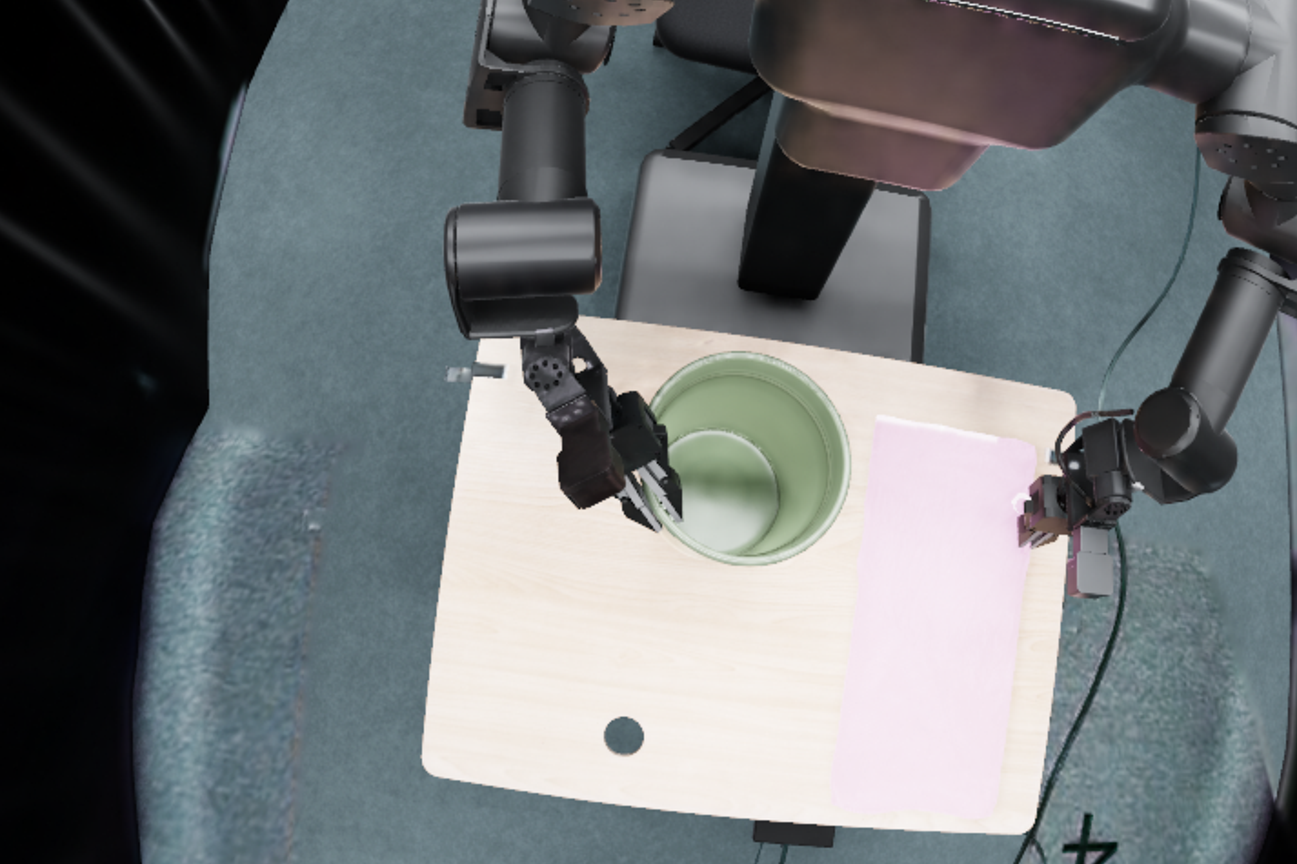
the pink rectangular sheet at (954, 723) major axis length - 49 centimetres
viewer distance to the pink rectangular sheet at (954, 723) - 105 centimetres
